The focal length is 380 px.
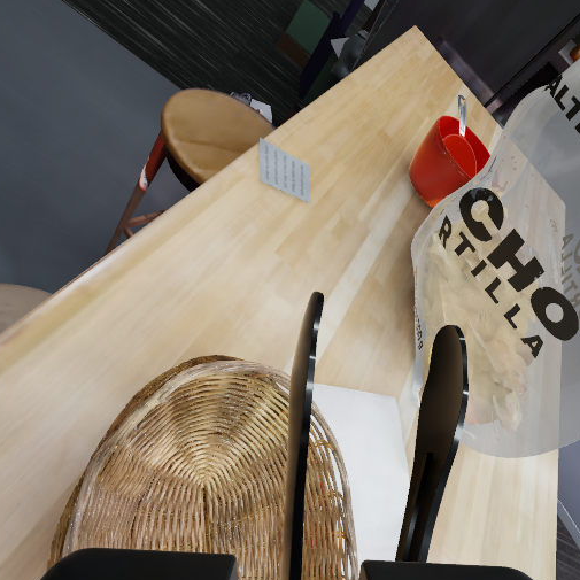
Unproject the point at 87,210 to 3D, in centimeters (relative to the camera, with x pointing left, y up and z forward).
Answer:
(71.2, 26.6, 142.1)

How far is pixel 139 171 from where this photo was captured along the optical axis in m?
1.620

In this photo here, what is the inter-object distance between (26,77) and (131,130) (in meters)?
0.376

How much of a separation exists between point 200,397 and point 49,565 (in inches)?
4.34

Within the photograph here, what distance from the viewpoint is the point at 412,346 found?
46.7 cm

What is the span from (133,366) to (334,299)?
230 millimetres

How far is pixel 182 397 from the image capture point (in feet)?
0.781

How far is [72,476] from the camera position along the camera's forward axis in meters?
0.240

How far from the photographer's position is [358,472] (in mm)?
340

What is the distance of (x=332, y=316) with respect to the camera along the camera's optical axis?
423 mm

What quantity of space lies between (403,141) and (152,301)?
1.840 ft

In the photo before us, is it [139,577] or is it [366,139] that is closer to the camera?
[139,577]

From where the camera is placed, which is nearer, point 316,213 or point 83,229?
point 316,213

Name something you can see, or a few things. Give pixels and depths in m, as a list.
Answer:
- brown wicker basket (118, 478): 0.208 m

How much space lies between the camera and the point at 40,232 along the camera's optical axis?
51.15 inches

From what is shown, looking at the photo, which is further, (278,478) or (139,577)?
(278,478)

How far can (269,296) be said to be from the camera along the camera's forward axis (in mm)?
392

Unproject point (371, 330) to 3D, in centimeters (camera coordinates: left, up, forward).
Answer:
(-9.6, -5.0, 44.4)
